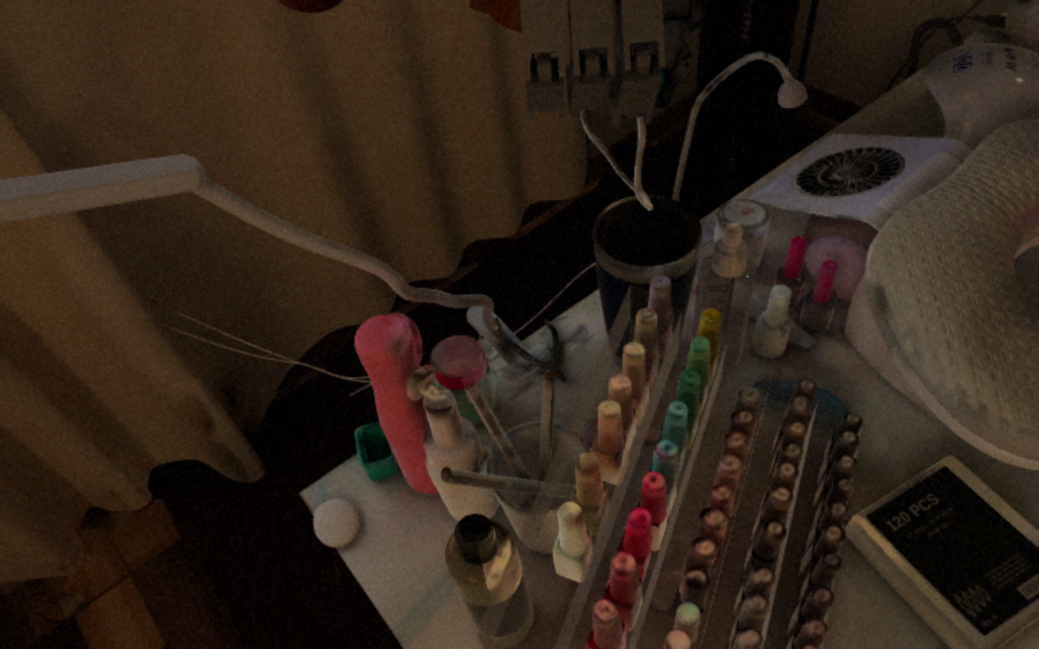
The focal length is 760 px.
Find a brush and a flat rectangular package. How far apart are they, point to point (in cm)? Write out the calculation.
Brush: at (460, 480), depth ~ 54.0 cm
Flat rectangular package: at (962, 567), depth ~ 57.0 cm
Gap in the image plane ~ 38.3 cm
Depth gap = 57.0 - 54.0 = 3.0 cm
Distance = sqrt(gap in the image plane**2 + depth gap**2) = sqrt(38.3**2 + 3.0**2) = 38.4 cm
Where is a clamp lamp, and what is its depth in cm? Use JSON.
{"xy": [125, 185], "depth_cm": 43.8}
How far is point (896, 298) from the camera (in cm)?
63.0
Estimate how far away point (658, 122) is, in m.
2.179
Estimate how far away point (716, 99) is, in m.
1.299
